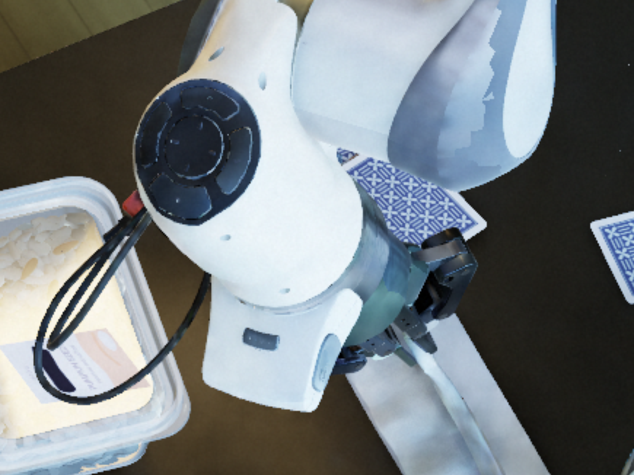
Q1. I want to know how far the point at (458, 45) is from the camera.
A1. 1.58 m

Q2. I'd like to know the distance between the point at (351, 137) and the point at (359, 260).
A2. 0.09 m

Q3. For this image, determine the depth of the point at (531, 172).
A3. 2.04 m

